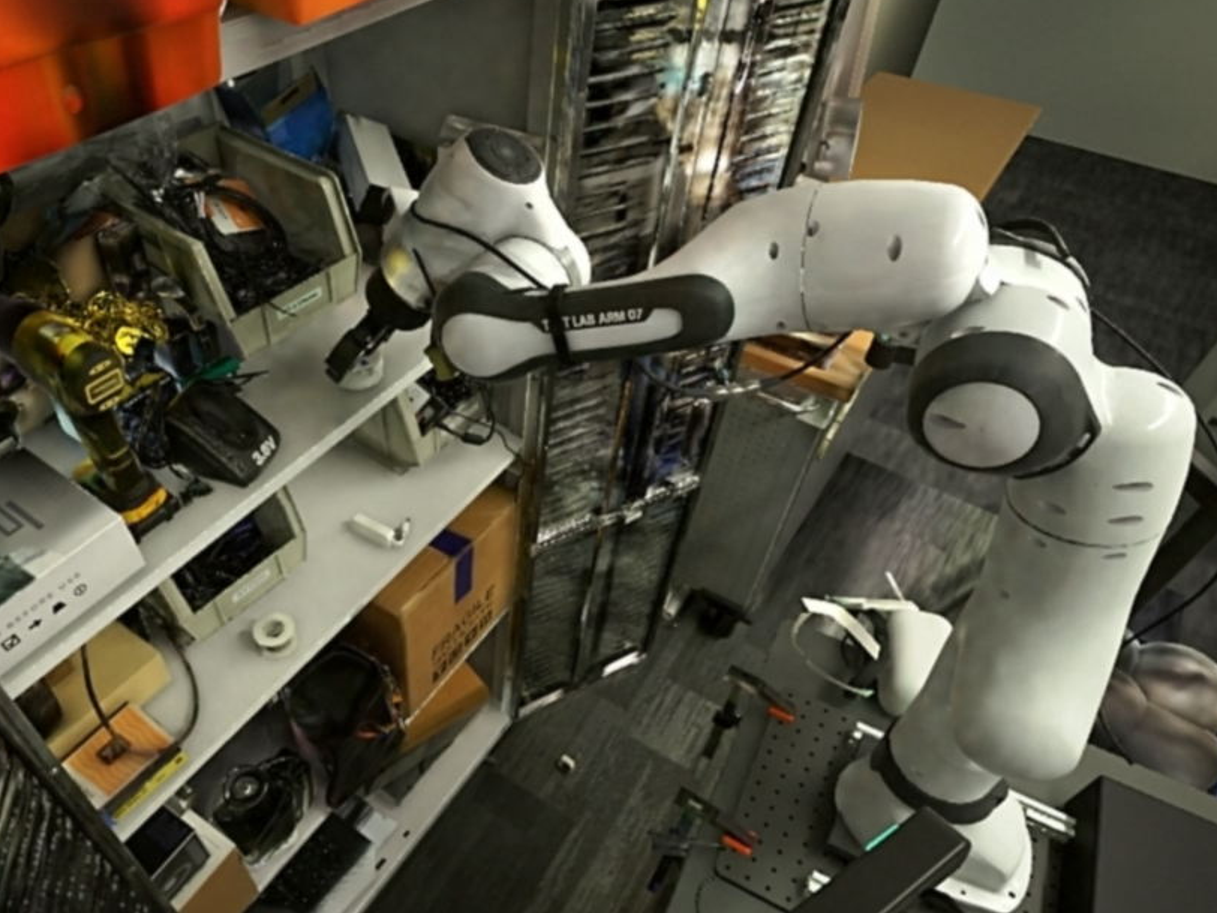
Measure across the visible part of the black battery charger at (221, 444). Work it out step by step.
Physical size ~ 11.1 cm
Endpoints: (170, 404), (259, 475)
Apparent size = sqrt((259 - 170)**2 + (475 - 404)**2) = 114 px
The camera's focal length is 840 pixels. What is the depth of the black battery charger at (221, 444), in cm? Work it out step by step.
Depth = focal length * physical size / apparent size = 840 * 11.1 / 114 = 81.8 cm
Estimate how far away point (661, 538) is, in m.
1.793
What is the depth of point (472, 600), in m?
1.528
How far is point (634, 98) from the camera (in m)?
1.016
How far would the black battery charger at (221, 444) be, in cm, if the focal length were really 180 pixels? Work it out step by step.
Depth = focal length * physical size / apparent size = 180 * 11.1 / 114 = 17.5 cm
